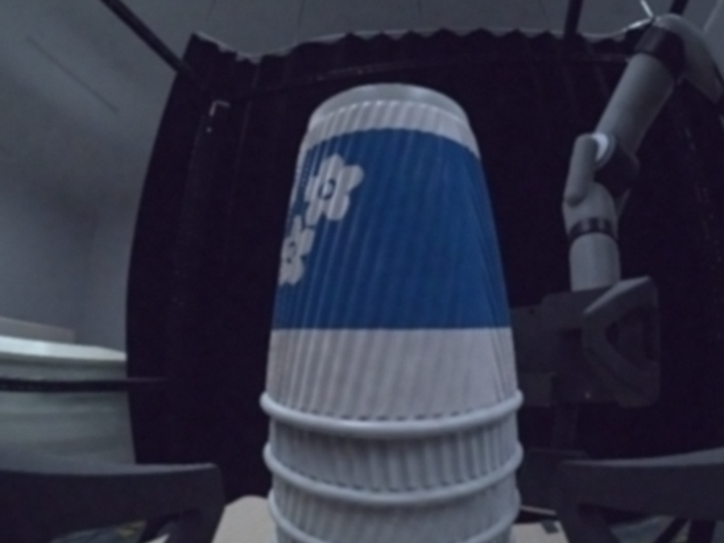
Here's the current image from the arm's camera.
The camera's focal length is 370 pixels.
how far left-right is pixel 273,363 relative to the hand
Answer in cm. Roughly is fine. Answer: 3cm to the left
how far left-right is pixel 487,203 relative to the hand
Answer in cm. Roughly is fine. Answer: 3cm to the right
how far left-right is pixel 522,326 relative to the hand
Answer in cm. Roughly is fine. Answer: 10cm to the right
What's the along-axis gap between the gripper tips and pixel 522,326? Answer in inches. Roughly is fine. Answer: 6in
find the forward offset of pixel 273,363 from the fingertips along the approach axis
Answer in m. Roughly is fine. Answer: 0.01m
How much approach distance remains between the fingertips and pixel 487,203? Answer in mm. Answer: 18mm
